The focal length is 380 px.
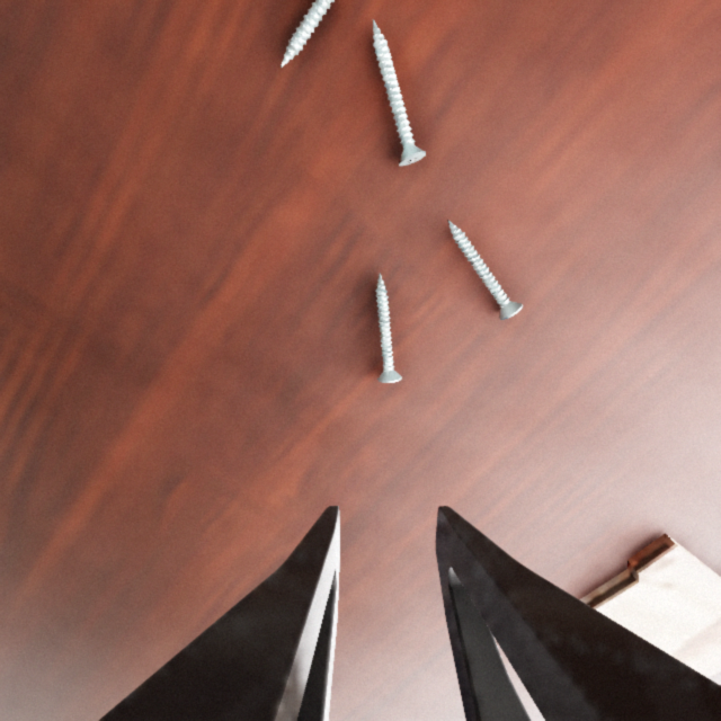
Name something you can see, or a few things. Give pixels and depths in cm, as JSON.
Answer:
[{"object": "silver screw", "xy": [382, 300], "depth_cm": 11.8}]

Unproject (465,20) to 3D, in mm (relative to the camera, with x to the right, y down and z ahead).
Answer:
(27, -88, 98)

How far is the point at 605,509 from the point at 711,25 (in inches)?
5.99

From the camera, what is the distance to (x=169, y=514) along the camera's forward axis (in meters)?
0.15

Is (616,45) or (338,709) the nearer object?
(616,45)

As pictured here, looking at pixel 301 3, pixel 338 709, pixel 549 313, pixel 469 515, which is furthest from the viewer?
pixel 338 709

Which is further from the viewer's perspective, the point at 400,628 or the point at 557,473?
the point at 400,628

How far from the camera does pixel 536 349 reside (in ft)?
0.41

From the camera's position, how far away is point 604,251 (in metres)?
0.12

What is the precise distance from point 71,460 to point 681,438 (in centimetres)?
22.3

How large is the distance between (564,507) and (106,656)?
0.700 feet

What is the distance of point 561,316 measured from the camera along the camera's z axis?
12.3 cm

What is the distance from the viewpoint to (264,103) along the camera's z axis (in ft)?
0.34

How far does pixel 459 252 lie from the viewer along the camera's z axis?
117mm

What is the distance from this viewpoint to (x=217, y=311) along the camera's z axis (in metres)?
0.12

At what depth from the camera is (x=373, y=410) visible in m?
0.13

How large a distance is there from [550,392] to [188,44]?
0.489ft

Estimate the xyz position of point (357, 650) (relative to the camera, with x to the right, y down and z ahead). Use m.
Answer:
(-0.001, 0.132, 0.173)
